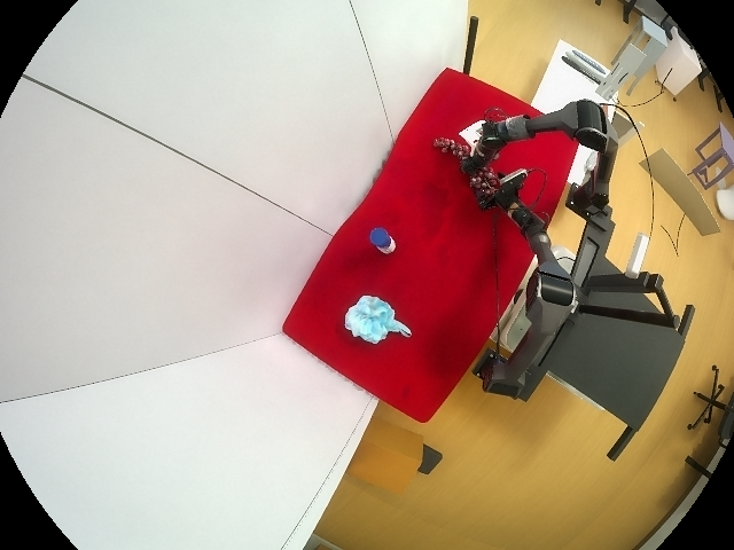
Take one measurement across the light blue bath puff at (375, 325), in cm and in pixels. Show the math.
True size: about 11.8 cm
Edges: (362, 337), (393, 310)
Size in the image = sqrt((393 - 362)^2 + (337 - 310)^2) = 41 px
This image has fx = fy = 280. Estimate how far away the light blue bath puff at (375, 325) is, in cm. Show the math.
Distance = focal length * true size / size in the image = 280 * 11.8 / 41 = 80.6 cm
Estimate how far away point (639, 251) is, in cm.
30.8
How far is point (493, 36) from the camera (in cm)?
150.4
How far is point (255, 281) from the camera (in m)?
0.639
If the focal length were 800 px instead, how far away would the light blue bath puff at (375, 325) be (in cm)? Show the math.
Distance = focal length * true size / size in the image = 800 * 11.8 / 41 = 230.2 cm
